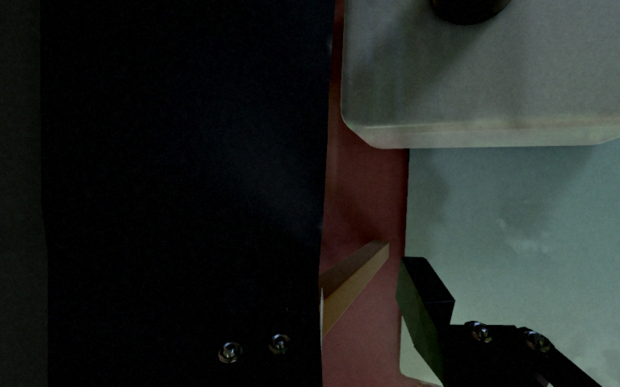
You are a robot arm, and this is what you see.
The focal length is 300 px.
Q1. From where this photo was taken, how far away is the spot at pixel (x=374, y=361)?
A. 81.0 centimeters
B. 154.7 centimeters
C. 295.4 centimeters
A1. A.

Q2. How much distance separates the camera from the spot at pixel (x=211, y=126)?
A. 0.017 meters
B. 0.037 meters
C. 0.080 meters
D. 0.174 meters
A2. C.

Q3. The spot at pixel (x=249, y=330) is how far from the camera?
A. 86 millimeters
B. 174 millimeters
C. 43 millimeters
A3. A.

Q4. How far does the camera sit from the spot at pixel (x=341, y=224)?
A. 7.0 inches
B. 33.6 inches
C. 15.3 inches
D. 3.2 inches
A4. B.

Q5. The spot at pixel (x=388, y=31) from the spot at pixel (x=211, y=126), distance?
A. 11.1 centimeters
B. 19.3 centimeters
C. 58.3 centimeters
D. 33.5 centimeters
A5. C.

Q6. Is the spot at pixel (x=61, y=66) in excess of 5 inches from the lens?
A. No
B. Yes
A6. A.

